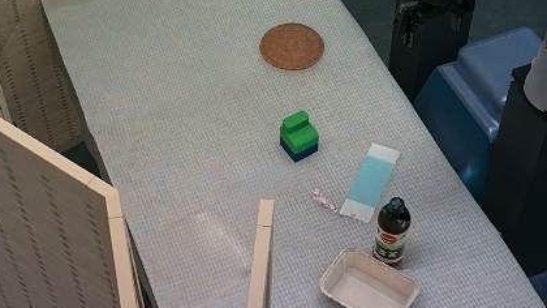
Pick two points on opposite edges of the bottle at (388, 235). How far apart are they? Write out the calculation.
Actual size ≈ 6.2 cm
Edges: (376, 233), (407, 238)
Apparent size = √((407 - 376)² + (238 - 233)²) = 31 px
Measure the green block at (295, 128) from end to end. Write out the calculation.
Actual size ≈ 8.1 cm
Edges: (289, 116), (305, 148)
Apparent size = √((305 - 289)² + (148 - 116)²) = 36 px
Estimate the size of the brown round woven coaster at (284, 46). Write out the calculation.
Actual size ≈ 16.0 cm
Edges: (259, 46), (324, 46)
Apparent size = 324 - 259 = 65 px
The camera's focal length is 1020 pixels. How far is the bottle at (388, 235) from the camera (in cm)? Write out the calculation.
Distance from the camera = focal length · actual size / apparent size = 1020 · 6.2 / 31 = 204.0 cm
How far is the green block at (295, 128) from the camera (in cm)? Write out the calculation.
Distance from the camera = focal length · actual size / apparent size = 1020 · 8.1 / 36 = 229.5 cm
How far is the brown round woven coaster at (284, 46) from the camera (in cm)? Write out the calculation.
Distance from the camera = focal length · actual size / apparent size = 1020 · 16.0 / 65 = 251.1 cm
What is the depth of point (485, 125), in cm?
240.9
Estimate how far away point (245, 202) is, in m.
2.235
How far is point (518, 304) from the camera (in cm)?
204.1
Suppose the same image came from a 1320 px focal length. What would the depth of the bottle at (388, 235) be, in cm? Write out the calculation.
Distance from the camera = focal length · actual size / apparent size = 1320 · 6.2 / 31 = 264.0 cm
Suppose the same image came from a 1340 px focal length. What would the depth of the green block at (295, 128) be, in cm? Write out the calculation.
Distance from the camera = focal length · actual size / apparent size = 1340 · 8.1 / 36 = 301.5 cm
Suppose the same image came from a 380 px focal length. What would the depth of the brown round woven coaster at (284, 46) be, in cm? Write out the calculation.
Distance from the camera = focal length · actual size / apparent size = 380 · 16.0 / 65 = 93.5 cm
